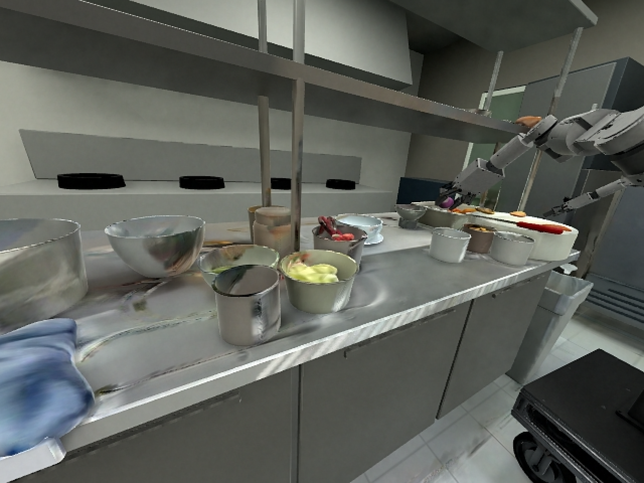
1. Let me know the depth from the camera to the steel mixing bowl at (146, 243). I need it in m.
roughly 0.53 m
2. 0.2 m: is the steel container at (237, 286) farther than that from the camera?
yes
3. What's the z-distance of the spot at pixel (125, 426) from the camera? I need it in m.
roughly 0.31 m
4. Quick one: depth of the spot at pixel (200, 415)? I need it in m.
roughly 0.40 m
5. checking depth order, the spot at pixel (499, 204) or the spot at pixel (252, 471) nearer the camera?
the spot at pixel (252, 471)
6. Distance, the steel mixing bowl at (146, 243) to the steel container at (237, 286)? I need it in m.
roughly 0.24 m
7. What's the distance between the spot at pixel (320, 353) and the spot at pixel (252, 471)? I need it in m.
roughly 0.35 m
